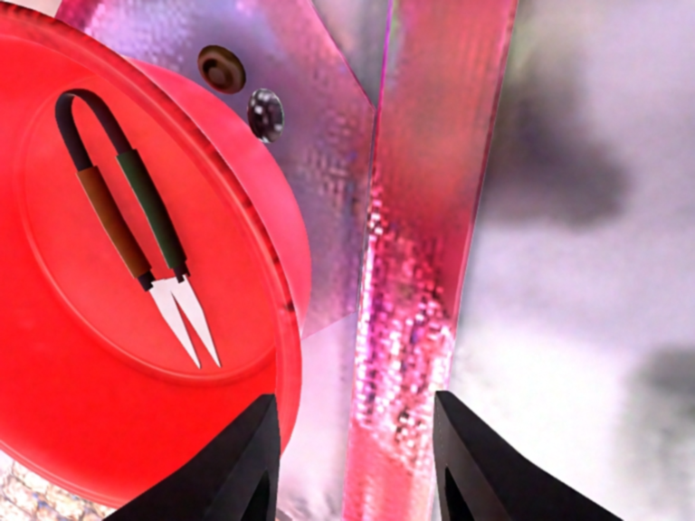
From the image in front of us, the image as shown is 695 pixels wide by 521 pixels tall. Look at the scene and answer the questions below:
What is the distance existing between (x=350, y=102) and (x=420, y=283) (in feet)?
0.18

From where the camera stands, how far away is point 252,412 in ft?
0.32

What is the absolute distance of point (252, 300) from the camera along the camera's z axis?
0.619 feet

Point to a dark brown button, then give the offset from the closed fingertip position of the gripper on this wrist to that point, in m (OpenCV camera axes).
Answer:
(225,68), offset (-0.036, -0.086, 0.039)

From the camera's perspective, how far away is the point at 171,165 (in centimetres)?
17.7

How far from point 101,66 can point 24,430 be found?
5.71 inches

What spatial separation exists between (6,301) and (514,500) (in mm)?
208

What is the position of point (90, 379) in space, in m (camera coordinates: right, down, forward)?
(-0.101, 0.047, 0.214)

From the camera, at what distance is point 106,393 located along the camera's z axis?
0.21 metres

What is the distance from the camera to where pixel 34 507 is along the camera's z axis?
284 mm

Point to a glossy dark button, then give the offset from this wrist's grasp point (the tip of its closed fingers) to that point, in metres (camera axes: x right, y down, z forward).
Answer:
(263, 103), offset (-0.025, -0.075, 0.038)

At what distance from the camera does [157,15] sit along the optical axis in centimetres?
15.8

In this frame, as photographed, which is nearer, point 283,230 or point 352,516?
point 283,230

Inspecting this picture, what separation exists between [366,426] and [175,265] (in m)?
0.09

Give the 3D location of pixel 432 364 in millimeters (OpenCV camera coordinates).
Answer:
(27, 33, 174)

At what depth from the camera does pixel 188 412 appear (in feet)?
0.67

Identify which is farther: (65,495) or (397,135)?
(65,495)

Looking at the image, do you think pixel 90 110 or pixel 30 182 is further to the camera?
pixel 30 182

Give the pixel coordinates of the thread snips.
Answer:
(171,251)

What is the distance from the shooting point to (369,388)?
0.19 metres
